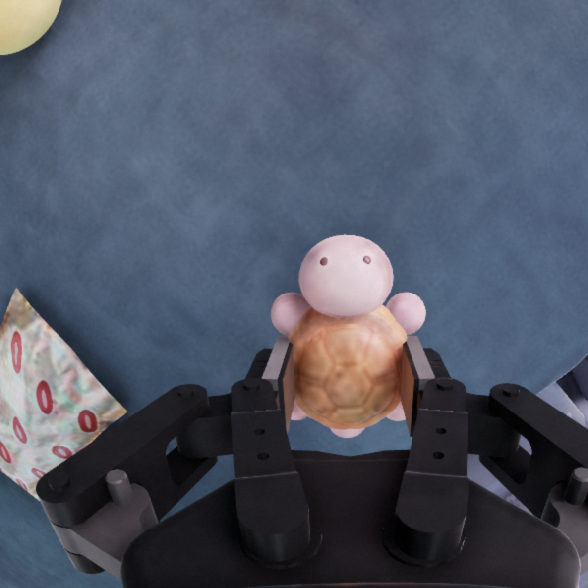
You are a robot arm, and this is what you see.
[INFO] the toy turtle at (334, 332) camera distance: 0.148 m
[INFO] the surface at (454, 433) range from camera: 0.087 m
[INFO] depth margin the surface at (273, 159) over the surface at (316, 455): 0.096 m
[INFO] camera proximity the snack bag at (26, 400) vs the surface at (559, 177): the surface at (559, 177)
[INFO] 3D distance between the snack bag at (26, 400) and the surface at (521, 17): 0.339 m
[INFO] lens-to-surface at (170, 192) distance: 0.201 m
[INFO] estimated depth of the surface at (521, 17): 0.157 m
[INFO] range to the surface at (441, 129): 0.179 m
